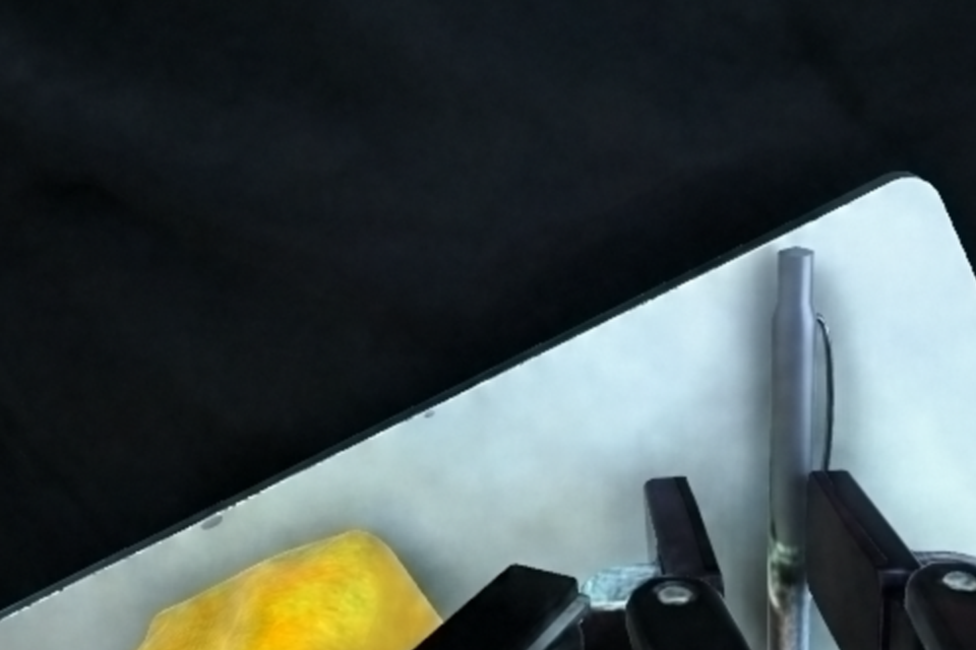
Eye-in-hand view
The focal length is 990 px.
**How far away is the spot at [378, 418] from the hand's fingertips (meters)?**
0.070

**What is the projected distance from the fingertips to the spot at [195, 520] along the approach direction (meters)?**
0.019

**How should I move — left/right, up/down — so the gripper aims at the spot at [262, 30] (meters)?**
0.080 left / 0.082 up

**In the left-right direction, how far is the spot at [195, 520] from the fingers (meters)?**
0.100 left

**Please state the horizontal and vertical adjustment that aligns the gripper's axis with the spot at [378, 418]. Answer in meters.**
0.065 left / 0.012 up

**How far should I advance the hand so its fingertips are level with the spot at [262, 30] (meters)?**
0.012

